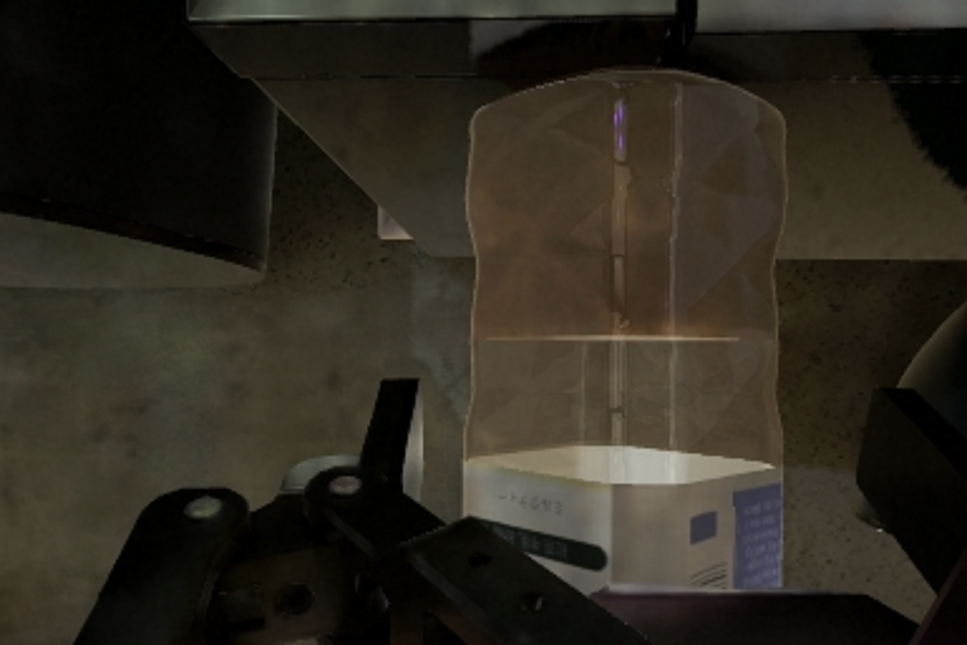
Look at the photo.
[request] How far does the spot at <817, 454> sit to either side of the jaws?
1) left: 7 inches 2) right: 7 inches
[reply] 2
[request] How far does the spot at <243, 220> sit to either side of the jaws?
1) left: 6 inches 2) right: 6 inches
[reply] 1
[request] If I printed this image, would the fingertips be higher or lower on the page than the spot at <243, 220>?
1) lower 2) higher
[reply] 1
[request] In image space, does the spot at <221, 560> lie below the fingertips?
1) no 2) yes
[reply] 2
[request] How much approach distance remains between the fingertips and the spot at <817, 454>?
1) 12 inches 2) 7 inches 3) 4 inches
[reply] 1
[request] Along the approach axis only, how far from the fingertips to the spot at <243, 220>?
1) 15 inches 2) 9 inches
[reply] 2
